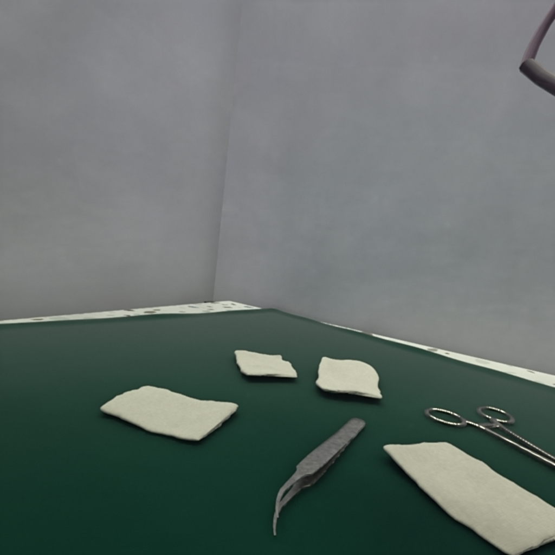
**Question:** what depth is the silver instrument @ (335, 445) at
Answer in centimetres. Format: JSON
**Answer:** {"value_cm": 21.6}

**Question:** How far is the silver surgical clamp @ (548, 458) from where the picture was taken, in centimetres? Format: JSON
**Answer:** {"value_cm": 23.5}

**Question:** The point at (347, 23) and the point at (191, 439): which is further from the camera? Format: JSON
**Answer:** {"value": "point at (347, 23)"}

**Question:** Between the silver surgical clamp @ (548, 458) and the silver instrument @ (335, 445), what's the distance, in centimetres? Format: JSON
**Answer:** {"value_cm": 13.4}

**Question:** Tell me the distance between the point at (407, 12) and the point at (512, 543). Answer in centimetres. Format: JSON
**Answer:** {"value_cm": 63.5}

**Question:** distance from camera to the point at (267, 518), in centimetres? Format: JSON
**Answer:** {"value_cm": 15.9}

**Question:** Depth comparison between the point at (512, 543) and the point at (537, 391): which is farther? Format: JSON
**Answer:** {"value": "point at (537, 391)"}

